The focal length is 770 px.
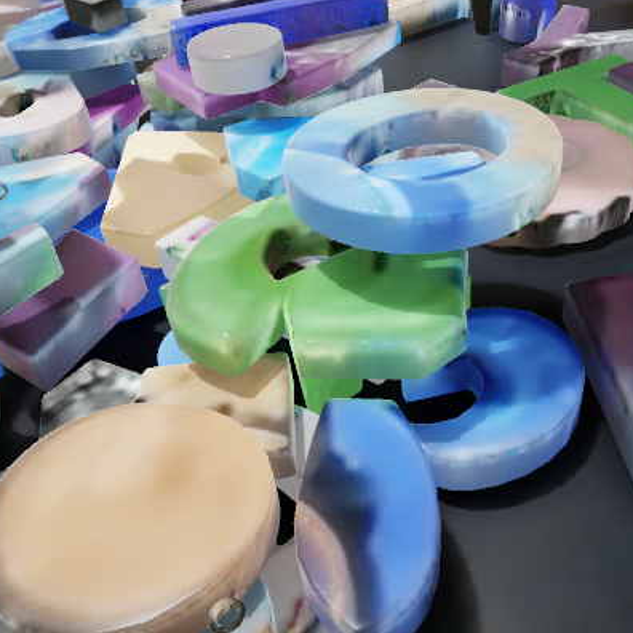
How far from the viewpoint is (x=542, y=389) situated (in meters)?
0.120

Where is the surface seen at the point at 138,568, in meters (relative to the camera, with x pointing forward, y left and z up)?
(0.089, 0.020, -0.029)

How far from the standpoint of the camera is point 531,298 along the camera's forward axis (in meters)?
0.151

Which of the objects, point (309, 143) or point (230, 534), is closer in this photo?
point (230, 534)

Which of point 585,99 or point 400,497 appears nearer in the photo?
point 400,497

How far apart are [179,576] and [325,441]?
0.090 feet

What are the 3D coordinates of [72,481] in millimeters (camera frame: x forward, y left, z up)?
(101, 31, -21)

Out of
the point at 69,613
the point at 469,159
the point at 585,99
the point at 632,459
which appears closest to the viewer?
the point at 69,613

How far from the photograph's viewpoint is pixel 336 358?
11.2cm

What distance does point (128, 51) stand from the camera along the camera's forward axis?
0.678 ft

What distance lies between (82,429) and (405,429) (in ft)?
0.147

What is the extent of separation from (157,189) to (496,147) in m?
0.073

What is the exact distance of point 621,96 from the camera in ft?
0.642

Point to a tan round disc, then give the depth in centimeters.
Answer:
[123,571], 8.9 centimeters

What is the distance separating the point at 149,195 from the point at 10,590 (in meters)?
0.093

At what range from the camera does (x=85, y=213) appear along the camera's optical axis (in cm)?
17.5

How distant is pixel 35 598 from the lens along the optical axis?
0.088 meters

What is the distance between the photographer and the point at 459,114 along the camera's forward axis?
0.440ft
